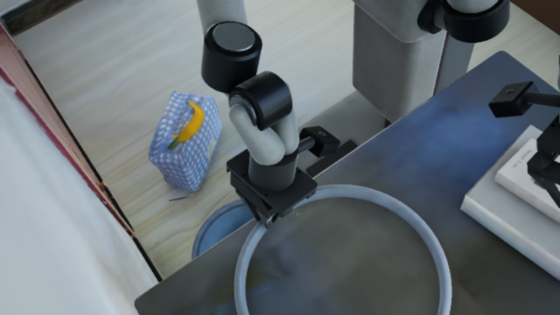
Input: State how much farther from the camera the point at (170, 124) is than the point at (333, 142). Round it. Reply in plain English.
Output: Roughly 33 inches farther from the camera.
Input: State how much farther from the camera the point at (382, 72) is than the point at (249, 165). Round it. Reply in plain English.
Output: Roughly 16 inches farther from the camera.
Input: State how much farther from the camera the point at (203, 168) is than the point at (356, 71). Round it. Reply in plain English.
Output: Roughly 19 inches farther from the camera.
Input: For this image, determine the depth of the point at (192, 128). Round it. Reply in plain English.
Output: Around 61 inches.
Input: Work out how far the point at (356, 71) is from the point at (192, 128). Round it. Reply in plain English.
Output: Roughly 22 inches.
